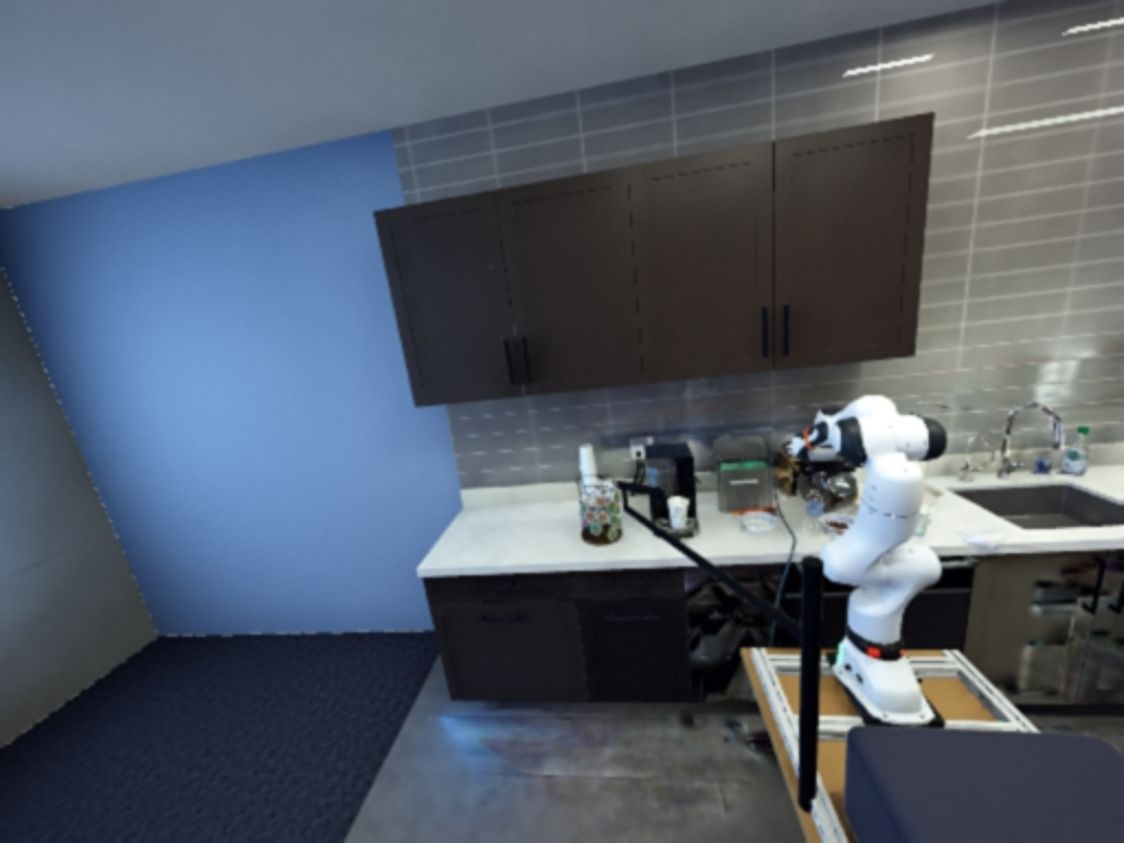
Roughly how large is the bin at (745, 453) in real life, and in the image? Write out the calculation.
Real size ≈ 34.0 cm
Edges: (742, 436), (748, 509)
Apparent size = √((748 − 742)² + (509 − 436)²) = 73 px
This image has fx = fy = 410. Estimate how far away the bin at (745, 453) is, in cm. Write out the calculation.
Depth = focal length × real size / apparent size = 410 × 34.0 / 73 = 191.0 cm
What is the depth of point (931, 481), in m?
1.970
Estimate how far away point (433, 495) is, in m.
2.384
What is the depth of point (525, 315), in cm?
173.8
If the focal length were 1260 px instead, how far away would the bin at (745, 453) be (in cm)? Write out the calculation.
Depth = focal length × real size / apparent size = 1260 × 34.0 / 73 = 586.8 cm
